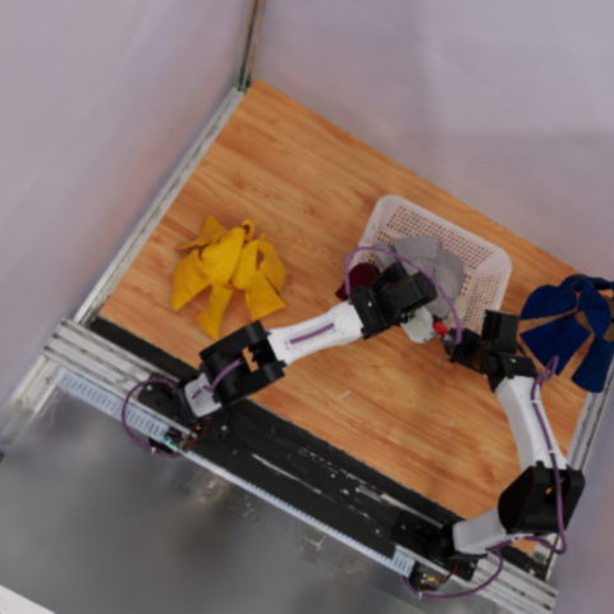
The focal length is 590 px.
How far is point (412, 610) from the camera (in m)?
1.25
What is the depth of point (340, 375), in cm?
134.0
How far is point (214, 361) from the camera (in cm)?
87.8
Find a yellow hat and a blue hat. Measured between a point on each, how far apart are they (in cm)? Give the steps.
Yellow hat: pixel (186, 284), depth ≈ 124.4 cm
Blue hat: pixel (564, 342), depth ≈ 127.8 cm
Difference across the image ≈ 81.9 cm
Depth difference = 127.8 - 124.4 = 3.4 cm
Distance = sqrt(difference across the image^2 + depth difference^2) = sqrt(81.9^2 + 3.4^2) = 82.0 cm
